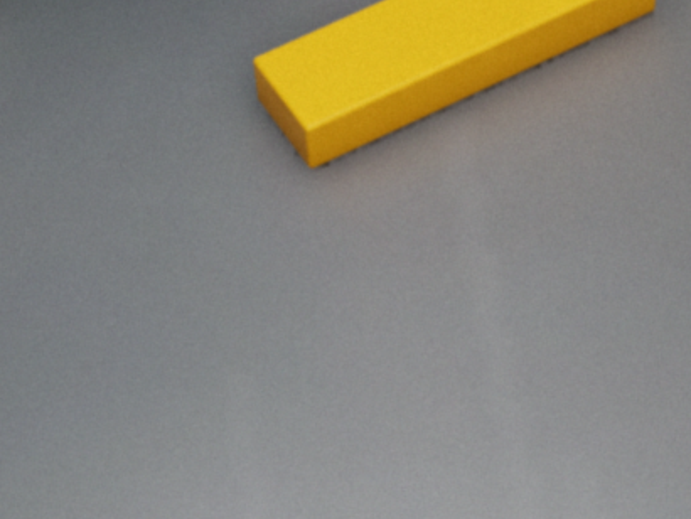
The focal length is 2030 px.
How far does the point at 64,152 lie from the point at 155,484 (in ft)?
0.31

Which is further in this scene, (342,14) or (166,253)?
(342,14)

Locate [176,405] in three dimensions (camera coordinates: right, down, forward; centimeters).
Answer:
(-3.6, 3.1, 43.2)

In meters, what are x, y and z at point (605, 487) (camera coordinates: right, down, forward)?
(0.052, 0.046, 0.415)

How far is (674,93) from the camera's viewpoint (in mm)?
479

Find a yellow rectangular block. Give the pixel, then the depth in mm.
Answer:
(317, 93), 464 mm

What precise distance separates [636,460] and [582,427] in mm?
13

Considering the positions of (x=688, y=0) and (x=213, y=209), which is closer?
(x=213, y=209)

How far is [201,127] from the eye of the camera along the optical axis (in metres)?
0.48

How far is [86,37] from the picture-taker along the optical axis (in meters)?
0.50

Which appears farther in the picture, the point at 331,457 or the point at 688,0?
the point at 688,0

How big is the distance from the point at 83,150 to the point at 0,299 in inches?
1.80

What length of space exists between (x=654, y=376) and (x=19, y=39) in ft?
0.59

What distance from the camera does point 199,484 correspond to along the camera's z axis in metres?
0.42

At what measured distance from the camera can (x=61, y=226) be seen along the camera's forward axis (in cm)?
46.3

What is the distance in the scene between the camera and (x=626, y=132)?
1.549 feet

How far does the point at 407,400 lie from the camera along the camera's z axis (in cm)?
43.0

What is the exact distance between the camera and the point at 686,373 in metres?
0.43
